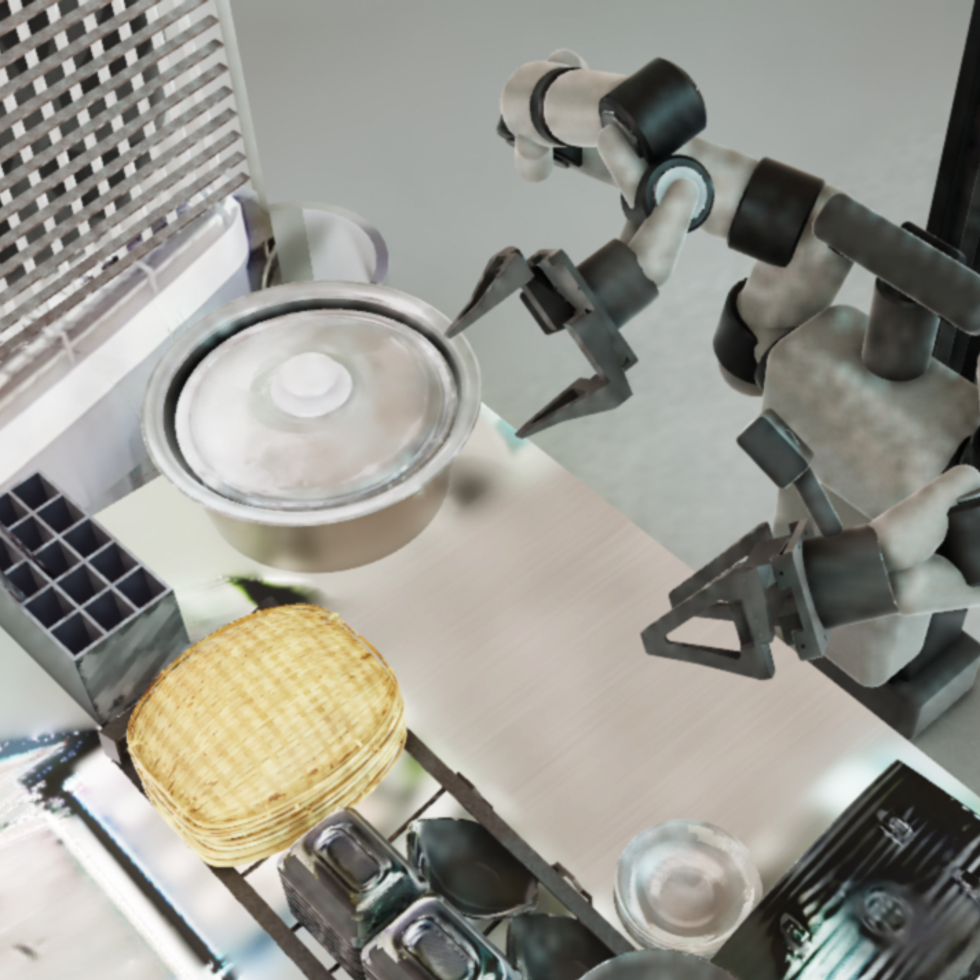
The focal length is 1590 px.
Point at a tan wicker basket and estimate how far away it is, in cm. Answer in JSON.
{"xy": [282, 790], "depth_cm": 107.9}
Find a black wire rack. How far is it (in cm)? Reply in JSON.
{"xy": [496, 823], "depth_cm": 113.5}
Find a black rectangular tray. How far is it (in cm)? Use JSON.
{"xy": [935, 914], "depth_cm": 103.5}
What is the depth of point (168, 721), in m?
1.103
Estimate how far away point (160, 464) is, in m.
1.269
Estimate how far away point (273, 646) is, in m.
1.126
